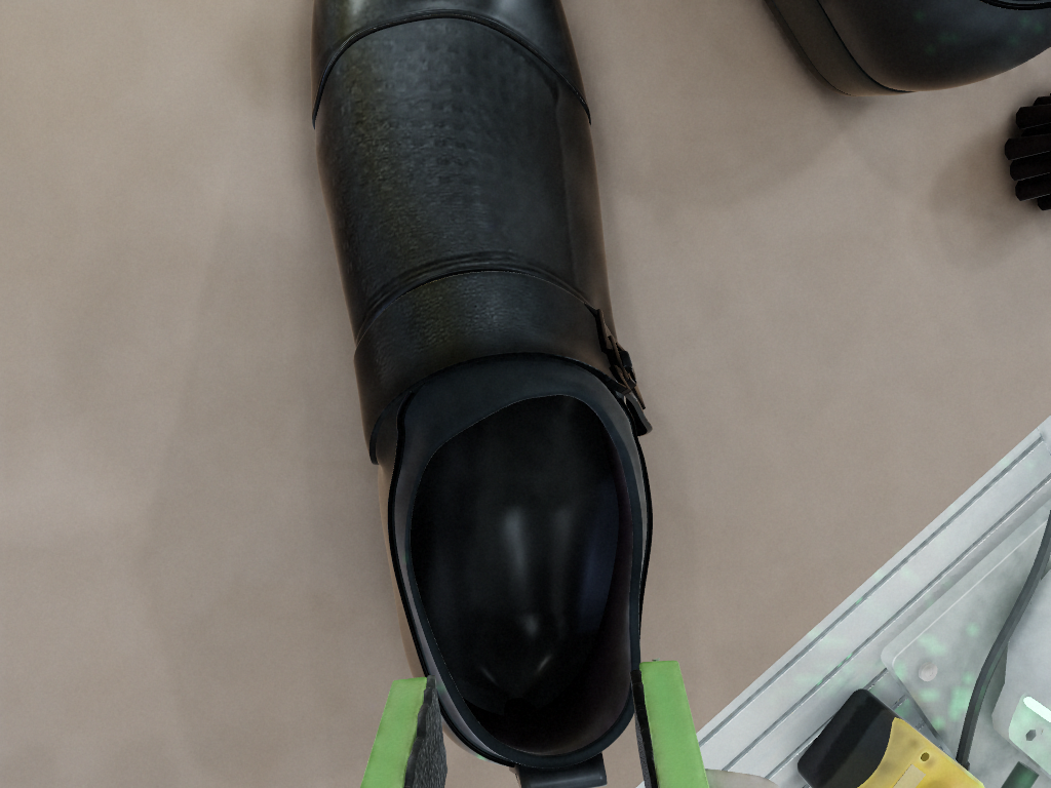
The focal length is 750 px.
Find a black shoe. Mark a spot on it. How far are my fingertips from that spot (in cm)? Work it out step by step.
Where the fingertips would meet: at (537, 710), depth: about 14.9 cm
Black shoe: at (514, 397), depth: about 16.3 cm
Ahead = object depth - fingertip depth = 16.3 - 14.9 = 1.4 cm
Right of the fingertips: about -0.5 cm
Down from the fingertips: about -6.2 cm
Total distance = sqrt(ahead^2 + right^2 + down^2) = sqrt(1.4^2 + (-0.5)^2 + (-6.2)^2) = 6.4 cm
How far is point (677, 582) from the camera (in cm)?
30.6
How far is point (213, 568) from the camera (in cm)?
25.6
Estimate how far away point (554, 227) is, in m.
0.201
